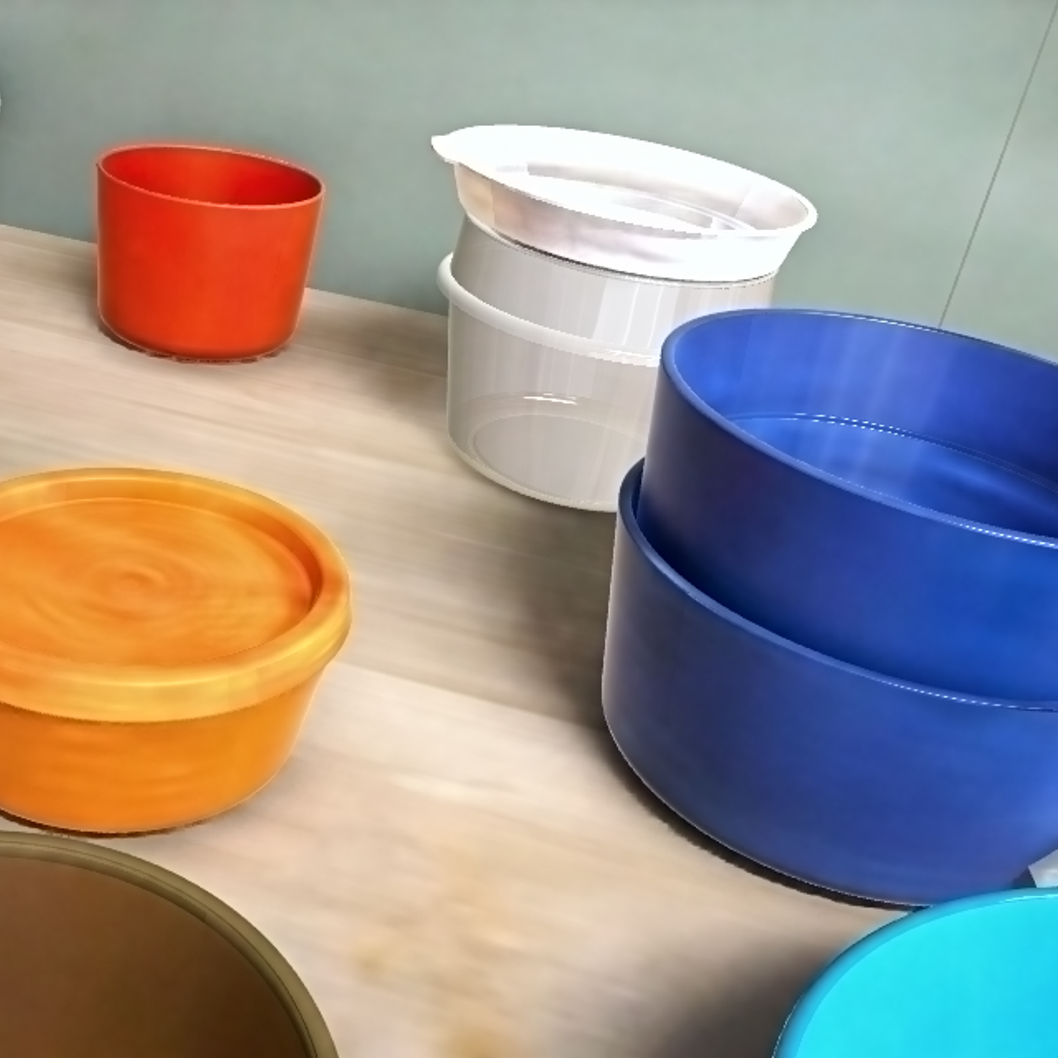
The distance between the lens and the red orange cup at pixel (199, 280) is 0.41 metres.
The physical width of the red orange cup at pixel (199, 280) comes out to 0.07 metres.
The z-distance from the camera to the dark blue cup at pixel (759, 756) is 0.23 metres.
